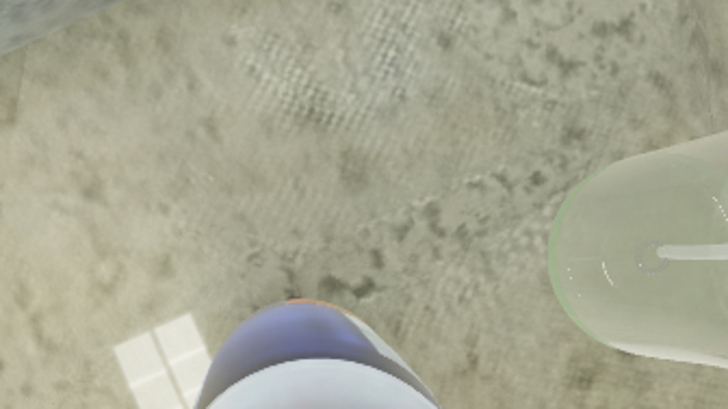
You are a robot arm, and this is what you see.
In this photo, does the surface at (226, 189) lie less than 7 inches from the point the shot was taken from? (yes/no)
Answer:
No
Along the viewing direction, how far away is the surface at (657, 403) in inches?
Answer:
Around 11.7 inches
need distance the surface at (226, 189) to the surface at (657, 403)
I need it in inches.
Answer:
Around 7.5 inches
